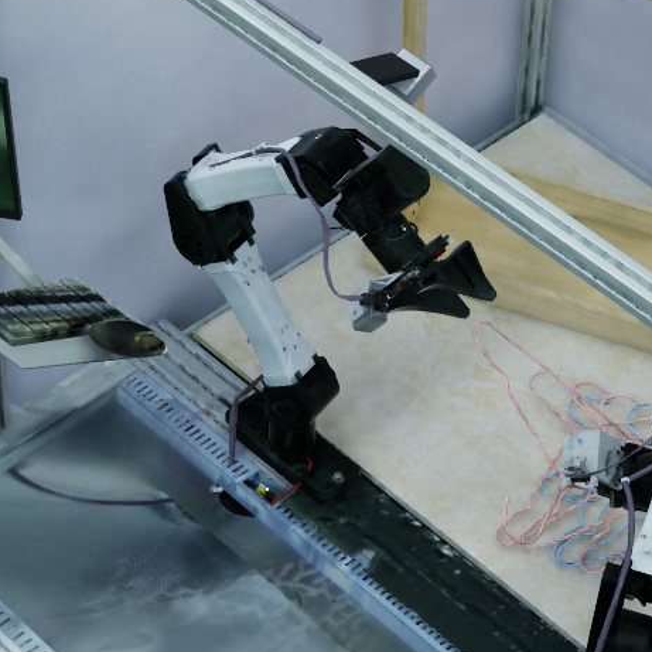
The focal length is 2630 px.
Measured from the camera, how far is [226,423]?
3.573 meters

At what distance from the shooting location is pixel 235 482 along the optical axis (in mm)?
3505

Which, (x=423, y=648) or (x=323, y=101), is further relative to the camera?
(x=323, y=101)

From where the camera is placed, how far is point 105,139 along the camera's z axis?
11.172 feet

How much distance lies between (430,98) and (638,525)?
790mm

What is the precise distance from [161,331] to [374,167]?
719 millimetres

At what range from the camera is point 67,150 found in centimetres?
336.2

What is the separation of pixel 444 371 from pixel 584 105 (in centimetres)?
57.7

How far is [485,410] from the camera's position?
11.798 ft

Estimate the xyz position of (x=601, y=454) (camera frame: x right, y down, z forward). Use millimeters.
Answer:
(322, 150, 3069)

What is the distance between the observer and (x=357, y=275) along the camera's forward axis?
3.780 meters

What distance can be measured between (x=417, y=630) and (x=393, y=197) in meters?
0.602

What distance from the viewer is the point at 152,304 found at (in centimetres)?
368.4

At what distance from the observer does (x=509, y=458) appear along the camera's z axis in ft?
11.597

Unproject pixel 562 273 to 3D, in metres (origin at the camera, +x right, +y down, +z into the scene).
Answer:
(0.340, -0.075, 3.780)

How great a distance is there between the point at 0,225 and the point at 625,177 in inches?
41.39

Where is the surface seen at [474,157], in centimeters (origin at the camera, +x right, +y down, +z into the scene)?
(13.7, -15.6, 242.6)

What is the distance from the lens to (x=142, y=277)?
363.2 centimetres

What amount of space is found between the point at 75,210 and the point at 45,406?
307 mm
